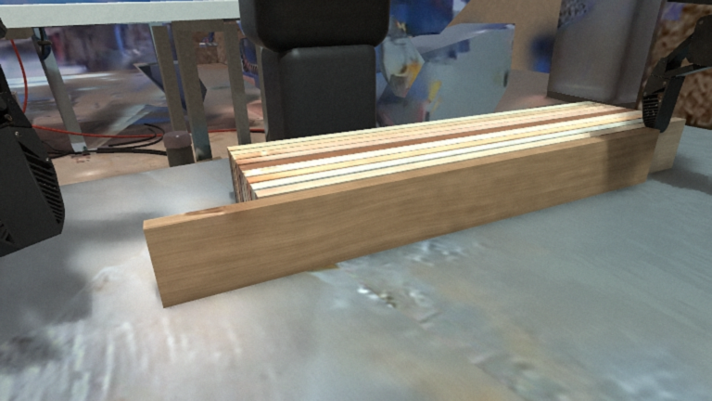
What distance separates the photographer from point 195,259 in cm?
28.4

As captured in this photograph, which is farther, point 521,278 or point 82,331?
point 521,278

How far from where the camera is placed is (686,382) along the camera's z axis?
0.730ft

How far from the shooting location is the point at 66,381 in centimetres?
23.1

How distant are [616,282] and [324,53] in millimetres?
522

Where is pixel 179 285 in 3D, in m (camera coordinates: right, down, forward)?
(-0.122, 0.059, 0.286)

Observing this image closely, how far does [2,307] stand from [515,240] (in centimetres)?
40.0

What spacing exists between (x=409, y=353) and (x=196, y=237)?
15.8cm

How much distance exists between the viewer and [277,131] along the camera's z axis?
0.729 metres

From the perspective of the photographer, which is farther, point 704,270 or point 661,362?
point 704,270

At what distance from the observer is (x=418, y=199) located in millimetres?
348

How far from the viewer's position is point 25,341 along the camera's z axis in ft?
0.858

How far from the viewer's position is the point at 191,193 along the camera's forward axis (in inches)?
18.83

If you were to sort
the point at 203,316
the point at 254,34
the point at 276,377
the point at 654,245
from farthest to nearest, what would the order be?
the point at 254,34 > the point at 654,245 > the point at 203,316 > the point at 276,377

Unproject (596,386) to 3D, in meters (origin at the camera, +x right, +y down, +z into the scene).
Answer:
(0.129, 0.100, 0.221)

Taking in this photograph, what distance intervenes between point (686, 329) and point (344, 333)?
0.215 m

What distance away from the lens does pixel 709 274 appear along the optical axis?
313 millimetres
